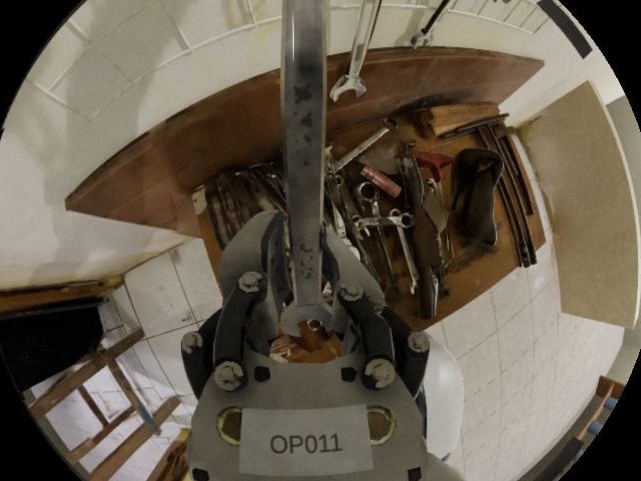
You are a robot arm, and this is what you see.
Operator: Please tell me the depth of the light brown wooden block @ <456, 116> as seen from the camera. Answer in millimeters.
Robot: About 313 millimeters from the camera.
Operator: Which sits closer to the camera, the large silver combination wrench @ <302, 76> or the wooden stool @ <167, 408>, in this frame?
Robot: The closer one is the large silver combination wrench.
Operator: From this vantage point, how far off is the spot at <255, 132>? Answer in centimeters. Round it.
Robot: 28 centimeters from the camera.
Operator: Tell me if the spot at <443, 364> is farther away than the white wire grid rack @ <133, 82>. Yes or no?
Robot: Yes
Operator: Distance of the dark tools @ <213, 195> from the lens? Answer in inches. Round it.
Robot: 12 inches from the camera.
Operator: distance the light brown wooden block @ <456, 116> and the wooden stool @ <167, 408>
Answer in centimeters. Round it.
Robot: Looks like 128 centimeters.
